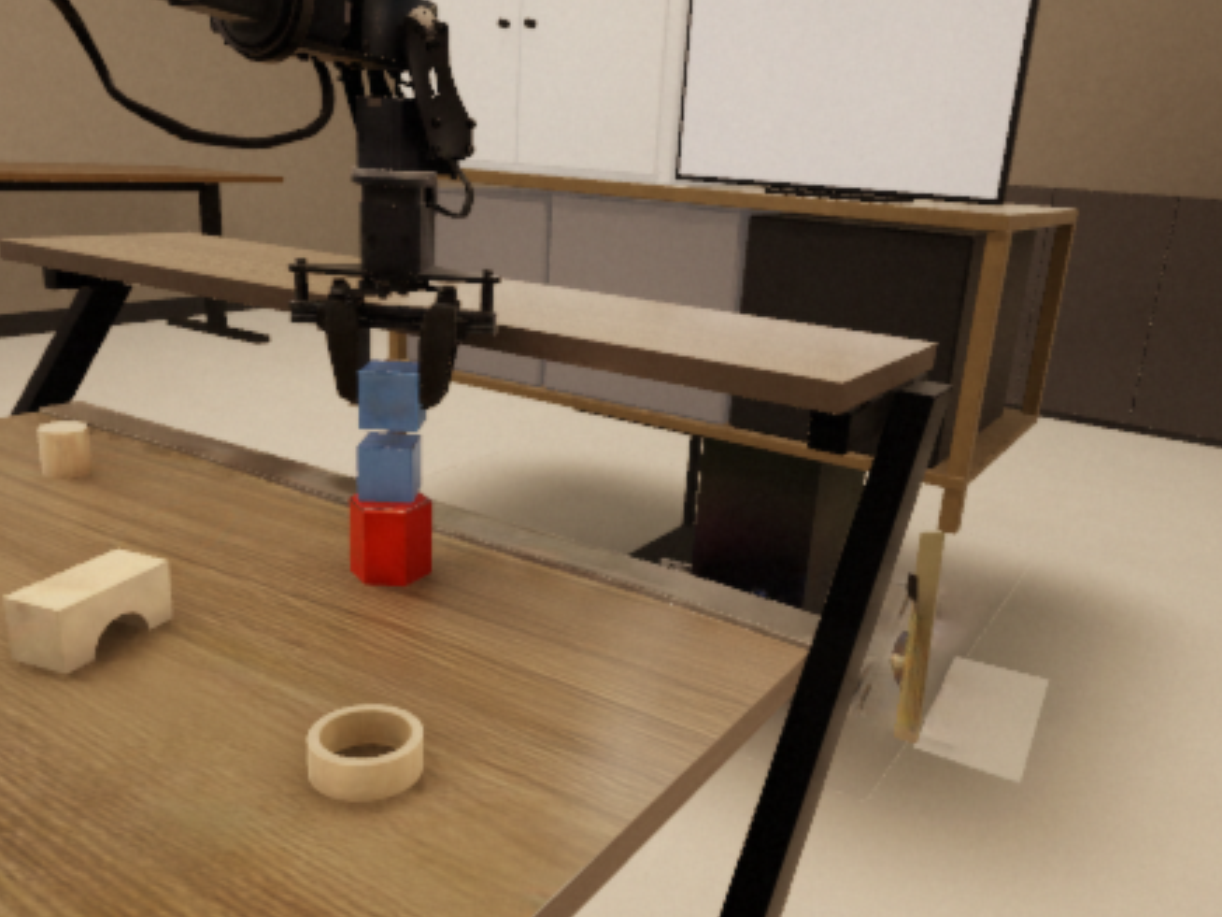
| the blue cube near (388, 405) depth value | 514 millimeters |
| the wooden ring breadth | 39 millimeters |
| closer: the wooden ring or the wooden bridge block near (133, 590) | the wooden ring |
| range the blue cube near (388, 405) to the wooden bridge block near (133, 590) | 143 millimeters |
